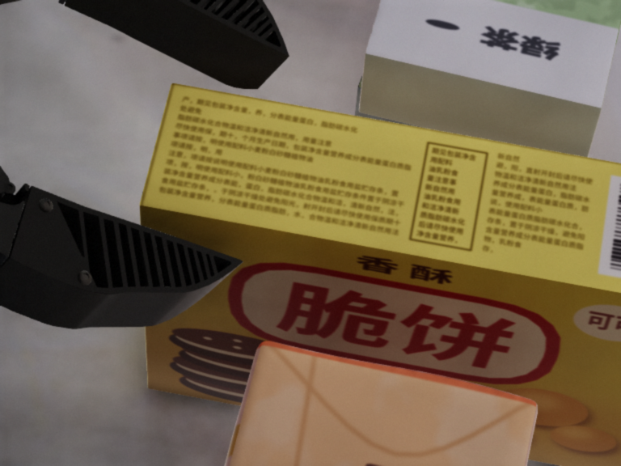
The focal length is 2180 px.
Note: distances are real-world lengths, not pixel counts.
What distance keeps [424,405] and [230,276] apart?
0.08 metres

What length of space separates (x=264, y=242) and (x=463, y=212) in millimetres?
56

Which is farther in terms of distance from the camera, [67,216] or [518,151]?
[518,151]

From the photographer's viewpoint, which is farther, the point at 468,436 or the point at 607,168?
the point at 607,168

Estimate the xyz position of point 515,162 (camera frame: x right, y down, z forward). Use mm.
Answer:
(58, -20, 612)

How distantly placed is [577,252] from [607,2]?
0.304 ft

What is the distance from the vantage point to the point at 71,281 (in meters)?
0.56

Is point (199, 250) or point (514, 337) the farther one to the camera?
point (514, 337)

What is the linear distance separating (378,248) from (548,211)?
0.05m

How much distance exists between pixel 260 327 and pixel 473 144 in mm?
87

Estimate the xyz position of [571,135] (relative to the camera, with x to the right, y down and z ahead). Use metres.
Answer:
(0.078, -0.029, 0.647)

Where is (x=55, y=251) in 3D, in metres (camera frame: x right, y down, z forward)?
(-0.066, 0.005, 0.562)

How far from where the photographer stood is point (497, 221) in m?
0.60

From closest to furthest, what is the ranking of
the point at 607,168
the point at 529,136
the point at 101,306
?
the point at 101,306
the point at 607,168
the point at 529,136

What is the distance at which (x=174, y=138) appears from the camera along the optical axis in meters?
0.61

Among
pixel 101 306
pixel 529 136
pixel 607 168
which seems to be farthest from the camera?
pixel 529 136

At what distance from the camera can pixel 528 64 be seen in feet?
2.10

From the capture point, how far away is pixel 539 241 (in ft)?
1.97

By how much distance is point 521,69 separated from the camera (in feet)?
2.09

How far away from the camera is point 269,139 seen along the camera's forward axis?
612mm

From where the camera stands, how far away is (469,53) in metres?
0.64

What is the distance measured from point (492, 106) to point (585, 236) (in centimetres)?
6.2

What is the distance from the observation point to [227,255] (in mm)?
584
